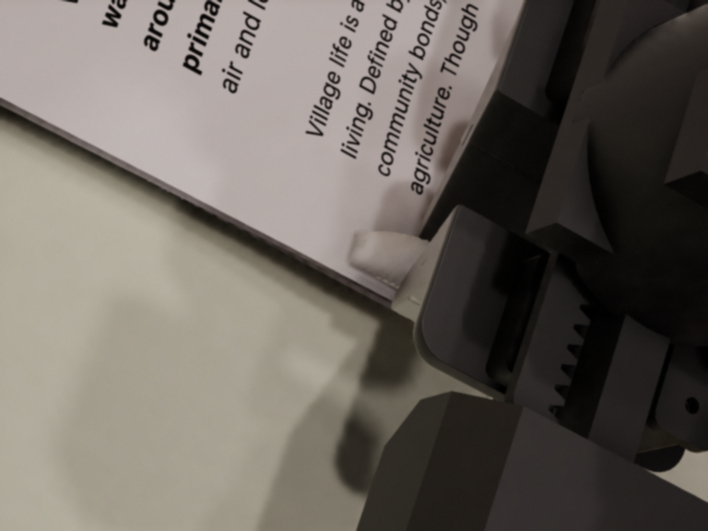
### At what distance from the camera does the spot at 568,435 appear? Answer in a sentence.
The depth is 448 mm.

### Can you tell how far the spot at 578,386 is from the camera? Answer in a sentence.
I'd estimate 468 mm.

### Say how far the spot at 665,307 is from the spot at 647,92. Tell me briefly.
Best guess: 39 mm.

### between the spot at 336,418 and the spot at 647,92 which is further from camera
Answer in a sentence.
I think the spot at 336,418.

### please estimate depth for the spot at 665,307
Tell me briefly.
Close to 457 mm.

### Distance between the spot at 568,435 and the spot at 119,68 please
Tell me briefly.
Around 140 mm, point to point.

